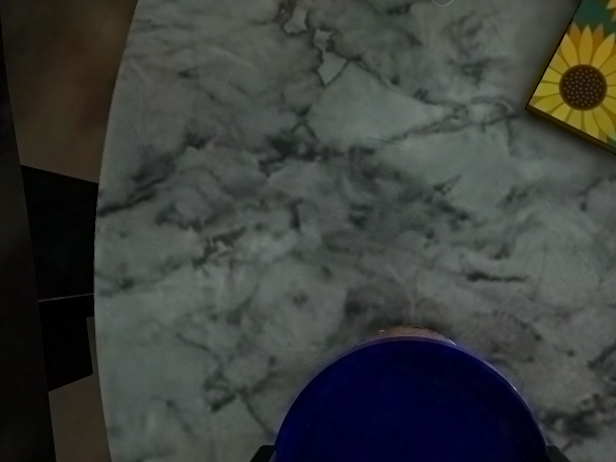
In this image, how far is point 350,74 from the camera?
0.223 m

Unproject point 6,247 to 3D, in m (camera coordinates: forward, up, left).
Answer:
(0.373, -0.014, 0.234)

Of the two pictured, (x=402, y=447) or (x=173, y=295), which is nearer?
(x=402, y=447)

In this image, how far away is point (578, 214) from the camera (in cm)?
18.8

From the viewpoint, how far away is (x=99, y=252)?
0.250 metres

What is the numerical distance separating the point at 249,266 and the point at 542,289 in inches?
6.46

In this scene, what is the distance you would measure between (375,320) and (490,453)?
0.106 meters

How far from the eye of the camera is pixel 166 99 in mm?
247

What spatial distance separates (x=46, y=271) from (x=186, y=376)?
0.908ft

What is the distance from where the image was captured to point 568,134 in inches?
7.54

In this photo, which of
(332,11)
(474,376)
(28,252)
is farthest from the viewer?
(28,252)

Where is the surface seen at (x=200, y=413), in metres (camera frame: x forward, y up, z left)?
(0.230, -0.102, 0.056)

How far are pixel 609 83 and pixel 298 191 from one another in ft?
0.594

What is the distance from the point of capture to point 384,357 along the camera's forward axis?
11.5 cm

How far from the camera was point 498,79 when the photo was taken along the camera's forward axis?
0.203m

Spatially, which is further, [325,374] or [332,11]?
[332,11]

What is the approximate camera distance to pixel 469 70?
0.679 feet

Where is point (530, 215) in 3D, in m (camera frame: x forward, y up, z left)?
(0.194, 0.009, -0.124)

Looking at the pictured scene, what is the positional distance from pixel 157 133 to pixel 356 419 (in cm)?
19.8

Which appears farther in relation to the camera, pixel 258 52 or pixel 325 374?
pixel 258 52

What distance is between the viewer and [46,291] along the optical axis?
43.4 cm

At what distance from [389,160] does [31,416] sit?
360 millimetres

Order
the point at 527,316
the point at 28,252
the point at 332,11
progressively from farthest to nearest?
the point at 28,252
the point at 332,11
the point at 527,316
